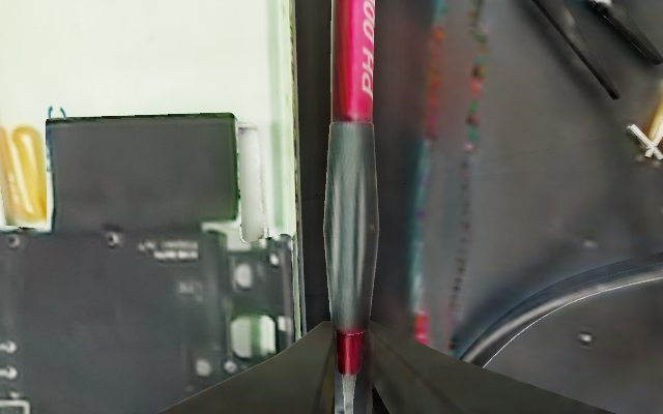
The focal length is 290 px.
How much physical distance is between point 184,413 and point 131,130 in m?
0.07

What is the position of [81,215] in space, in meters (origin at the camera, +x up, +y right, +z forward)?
(-0.002, -0.058, 0.068)

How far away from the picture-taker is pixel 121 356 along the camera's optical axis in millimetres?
68

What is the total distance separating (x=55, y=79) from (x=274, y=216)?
0.06 m

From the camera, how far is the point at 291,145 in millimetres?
66

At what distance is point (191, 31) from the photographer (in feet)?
0.21

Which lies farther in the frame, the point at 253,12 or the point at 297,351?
the point at 253,12

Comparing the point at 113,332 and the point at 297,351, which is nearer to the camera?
the point at 297,351

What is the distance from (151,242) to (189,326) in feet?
0.07

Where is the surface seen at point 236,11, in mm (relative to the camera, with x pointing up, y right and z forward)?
(44, -21, 65)

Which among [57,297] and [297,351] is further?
[57,297]

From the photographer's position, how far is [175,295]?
0.07m

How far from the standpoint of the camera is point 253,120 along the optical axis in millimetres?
68

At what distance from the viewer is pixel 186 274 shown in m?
0.07

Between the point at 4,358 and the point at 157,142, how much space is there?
0.204 ft

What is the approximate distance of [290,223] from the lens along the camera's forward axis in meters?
0.07

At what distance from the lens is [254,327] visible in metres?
0.07
